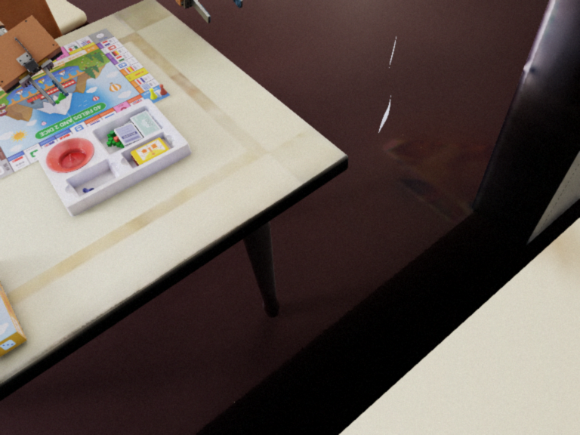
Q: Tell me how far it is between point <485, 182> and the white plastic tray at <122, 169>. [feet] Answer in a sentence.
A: My estimate is 4.1 ft.
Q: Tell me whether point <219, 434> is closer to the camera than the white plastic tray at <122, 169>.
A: No
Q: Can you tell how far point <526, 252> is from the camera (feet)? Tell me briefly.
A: Maybe 5.7 ft.
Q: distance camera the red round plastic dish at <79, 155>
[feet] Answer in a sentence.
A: I'd say 3.5 ft.
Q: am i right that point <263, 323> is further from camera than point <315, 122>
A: No
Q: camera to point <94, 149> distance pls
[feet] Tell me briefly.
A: Roughly 3.5 ft from the viewpoint.
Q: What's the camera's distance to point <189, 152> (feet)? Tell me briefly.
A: 3.5 ft from the camera.
